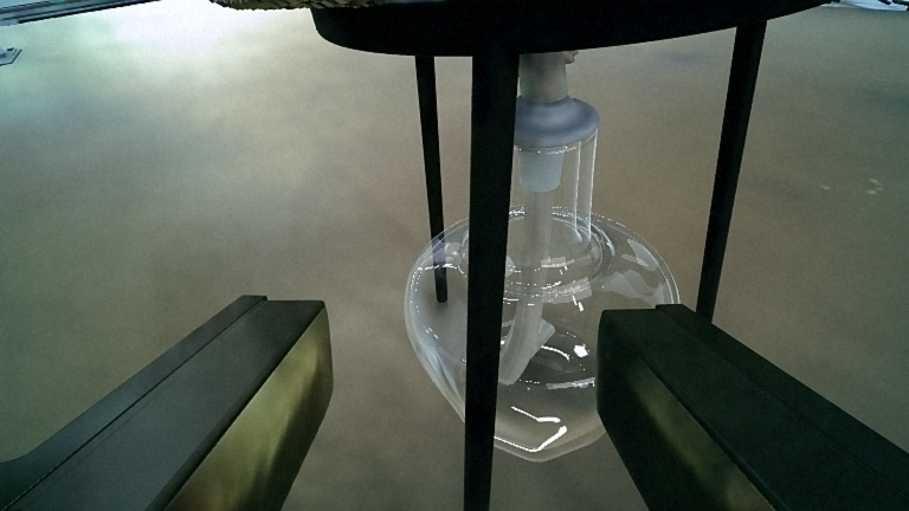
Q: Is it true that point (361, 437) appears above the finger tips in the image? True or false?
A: False.
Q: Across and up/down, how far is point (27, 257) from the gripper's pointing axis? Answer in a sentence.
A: To center point (27, 257) on the tool axis, the gripper moves 0.257 meters to the left and 0.028 meters down.
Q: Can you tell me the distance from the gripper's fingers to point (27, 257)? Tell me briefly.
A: Approximately 0.310 meters.
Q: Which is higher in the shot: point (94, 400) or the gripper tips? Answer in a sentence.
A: The gripper tips are higher in the shot.
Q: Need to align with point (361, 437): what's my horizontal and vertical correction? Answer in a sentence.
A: Move 0.034 meters to the left and 0.060 meters down.
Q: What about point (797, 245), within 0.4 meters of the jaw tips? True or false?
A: true
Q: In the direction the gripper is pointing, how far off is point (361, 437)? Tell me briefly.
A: 0.051 meters more.
